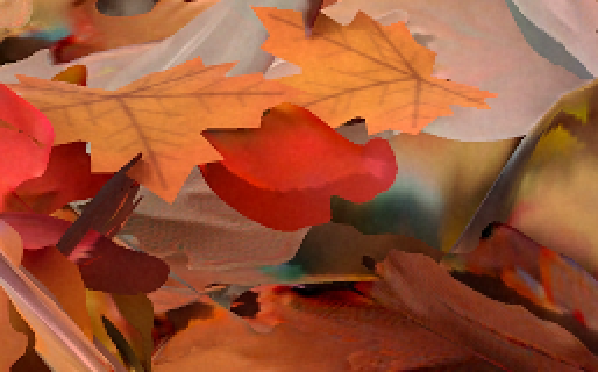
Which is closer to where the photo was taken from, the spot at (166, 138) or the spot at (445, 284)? The spot at (166, 138).
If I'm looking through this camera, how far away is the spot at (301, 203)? Around 924 mm.
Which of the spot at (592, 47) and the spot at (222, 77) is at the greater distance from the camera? The spot at (592, 47).
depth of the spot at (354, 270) Around 1096 mm.
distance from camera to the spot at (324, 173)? Around 914 mm.
